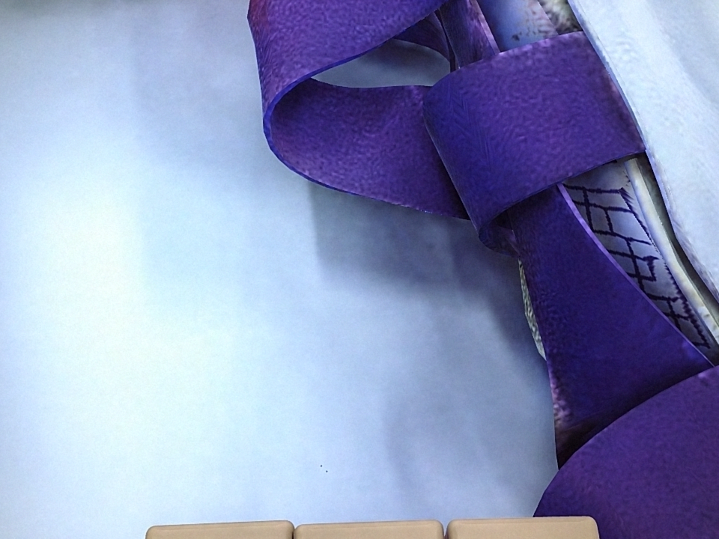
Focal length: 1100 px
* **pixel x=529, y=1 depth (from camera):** 255 mm
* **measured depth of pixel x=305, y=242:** 297 mm
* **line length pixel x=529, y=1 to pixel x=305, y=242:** 87 mm
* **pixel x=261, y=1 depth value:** 269 mm
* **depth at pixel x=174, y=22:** 337 mm
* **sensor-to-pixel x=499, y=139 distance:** 240 mm
